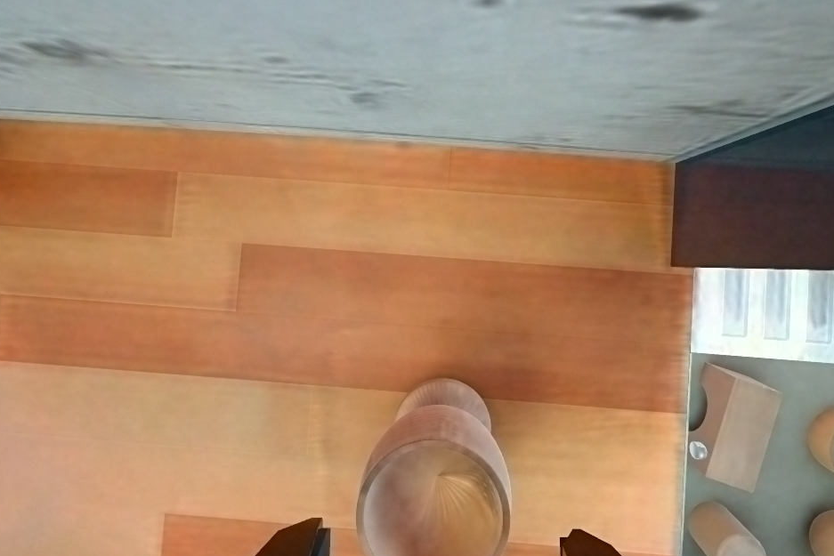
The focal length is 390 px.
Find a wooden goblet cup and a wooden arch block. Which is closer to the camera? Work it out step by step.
Wooden goblet cup: pixel (414, 526), depth ≈ 12.8 cm
Wooden arch block: pixel (733, 419), depth ≈ 22.9 cm
Compare the depths: 12.8 < 22.9
Closer to the camera: wooden goblet cup
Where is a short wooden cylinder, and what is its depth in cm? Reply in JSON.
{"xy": [718, 542], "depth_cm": 23.0}
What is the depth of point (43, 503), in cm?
17.2
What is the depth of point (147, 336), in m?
0.174
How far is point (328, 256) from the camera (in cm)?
17.4
